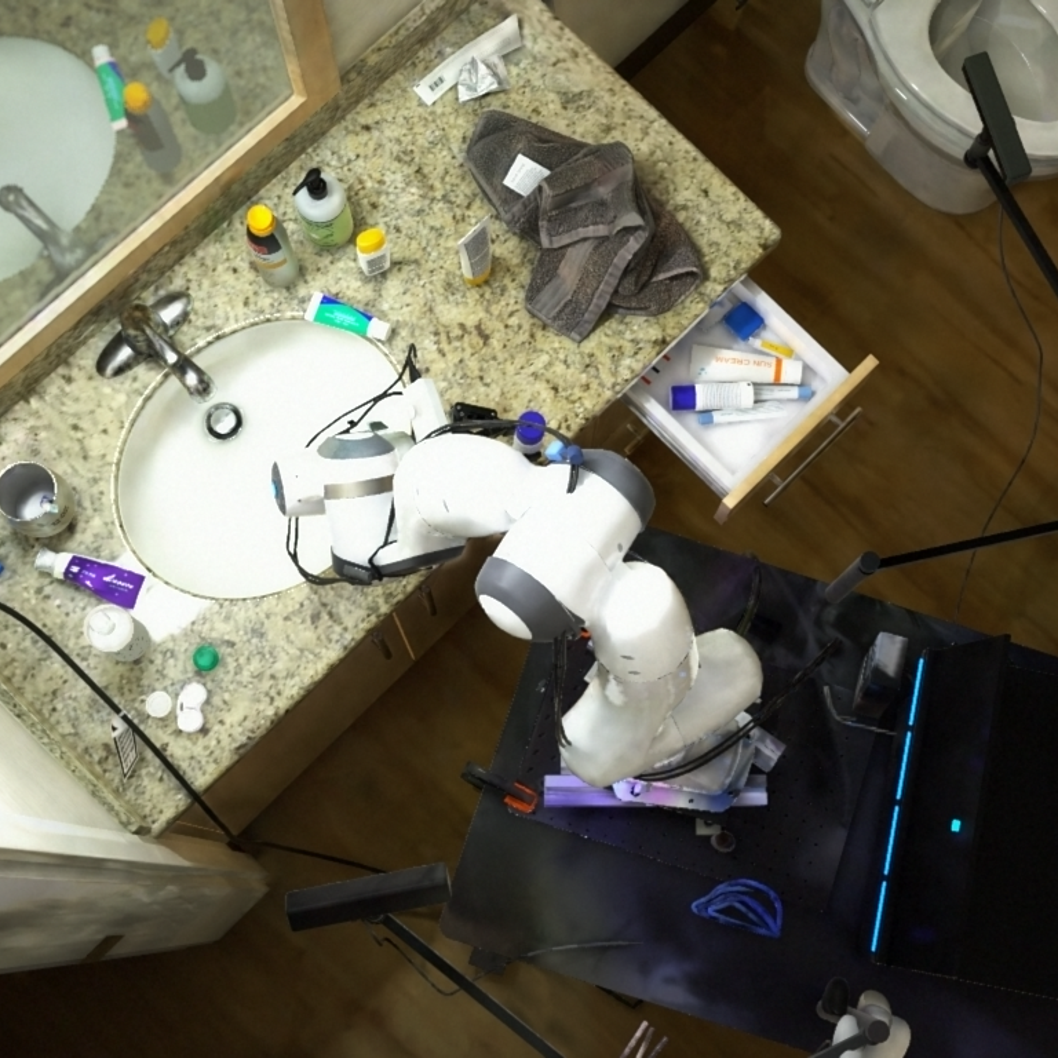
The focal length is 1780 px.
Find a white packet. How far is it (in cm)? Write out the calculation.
Location: (495, 39)
Edge pixels: (418, 94), (518, 28)
Size in pixels = sqrt((518 - 418)^2 + (94 - 28)^2) = 120 px
Real size: about 17.2 cm
Depth = focal length * real size / size in pixels = 1780 * 17.2 / 120 = 255.1 cm
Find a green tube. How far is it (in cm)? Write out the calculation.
Location: (331, 317)
Edge pixels: (310, 304), (373, 331)
Size in pixels = sqrt((373 - 310)^2 + (331 - 304)^2) = 69 px
Real size: about 9.9 cm
Depth = focal length * real size / size in pixels = 1780 * 9.9 / 69 = 255.4 cm
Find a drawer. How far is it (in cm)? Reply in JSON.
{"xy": [747, 447], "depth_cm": 257.1}
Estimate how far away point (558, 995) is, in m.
3.078
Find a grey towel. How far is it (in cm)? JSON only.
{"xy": [605, 211], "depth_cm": 240.7}
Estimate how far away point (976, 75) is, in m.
2.320
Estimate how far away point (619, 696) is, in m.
1.939
